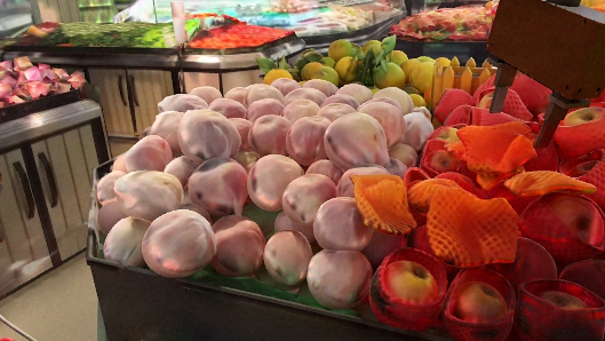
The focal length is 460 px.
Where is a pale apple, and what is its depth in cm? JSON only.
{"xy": [349, 147], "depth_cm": 70.5}
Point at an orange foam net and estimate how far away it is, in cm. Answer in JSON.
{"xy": [480, 142], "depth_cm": 61.3}
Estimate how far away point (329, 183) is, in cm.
65.7
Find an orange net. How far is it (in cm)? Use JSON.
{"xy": [385, 193], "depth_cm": 58.1}
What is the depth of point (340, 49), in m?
1.436
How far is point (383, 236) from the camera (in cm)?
62.5
